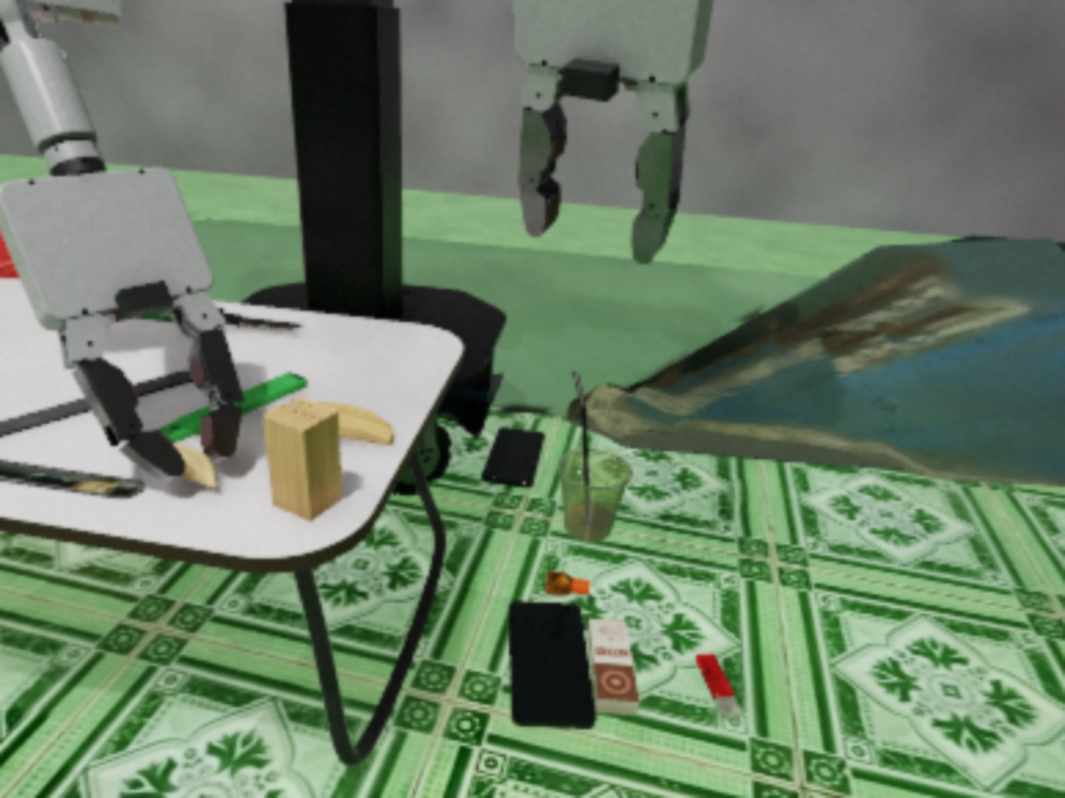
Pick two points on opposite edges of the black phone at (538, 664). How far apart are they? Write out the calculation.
Real size ≈ 10.8 cm
Edge pixels: (509, 664), (588, 664)
Apparent size = 588 − 509 = 79 px
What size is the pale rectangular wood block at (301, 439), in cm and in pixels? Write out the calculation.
Real size ≈ 11.3 cm
Edge pixels: (297, 396), (311, 520)
Apparent size = √((311 − 297)² + (520 − 396)²) = 125 px
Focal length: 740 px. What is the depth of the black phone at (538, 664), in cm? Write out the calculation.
Depth = focal length × real size ÷ apparent size = 740 × 10.8 ÷ 79 = 101.2 cm
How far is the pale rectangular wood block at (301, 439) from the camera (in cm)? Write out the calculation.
Depth = focal length × real size ÷ apparent size = 740 × 11.3 ÷ 125 = 66.9 cm
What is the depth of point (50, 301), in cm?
63.7
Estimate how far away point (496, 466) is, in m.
1.44
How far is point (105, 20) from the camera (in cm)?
95.1
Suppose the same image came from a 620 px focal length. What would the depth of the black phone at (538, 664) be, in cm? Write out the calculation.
Depth = focal length × real size ÷ apparent size = 620 × 10.8 ÷ 79 = 84.8 cm
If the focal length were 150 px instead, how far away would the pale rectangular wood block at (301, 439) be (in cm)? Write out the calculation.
Depth = focal length × real size ÷ apparent size = 150 × 11.3 ÷ 125 = 13.6 cm
